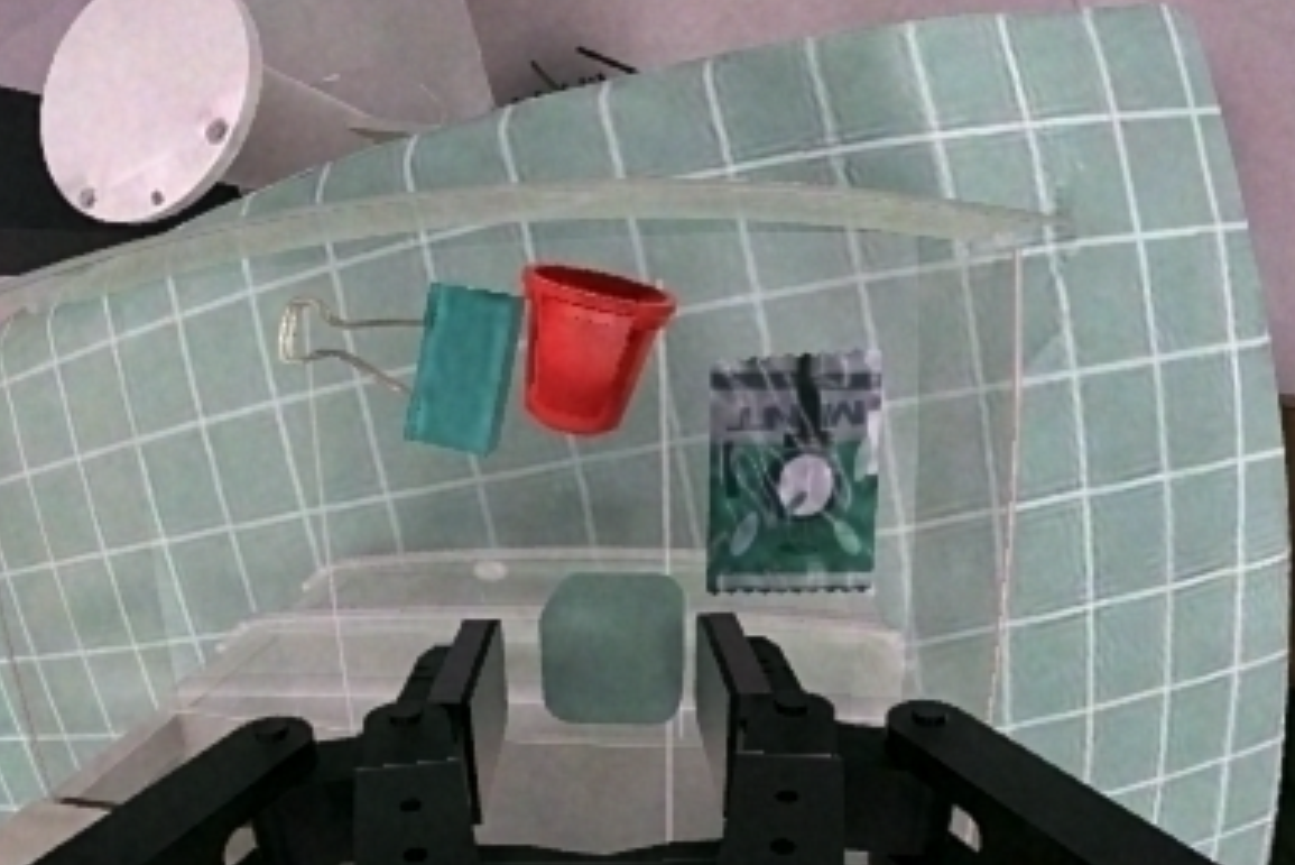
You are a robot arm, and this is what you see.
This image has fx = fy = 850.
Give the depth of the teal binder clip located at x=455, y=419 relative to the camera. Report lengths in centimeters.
17.4 centimeters or so.
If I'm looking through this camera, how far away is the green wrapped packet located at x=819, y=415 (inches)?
Roughly 6.5 inches from the viewpoint.
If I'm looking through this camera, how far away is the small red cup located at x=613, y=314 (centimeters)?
Roughly 14.6 centimeters from the viewpoint.
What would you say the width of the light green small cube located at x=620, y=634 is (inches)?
Best guess: 1.1 inches.
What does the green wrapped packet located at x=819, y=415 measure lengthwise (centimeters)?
Around 5.0 centimeters long.
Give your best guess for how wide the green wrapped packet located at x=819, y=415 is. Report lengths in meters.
Probably around 0.035 meters.
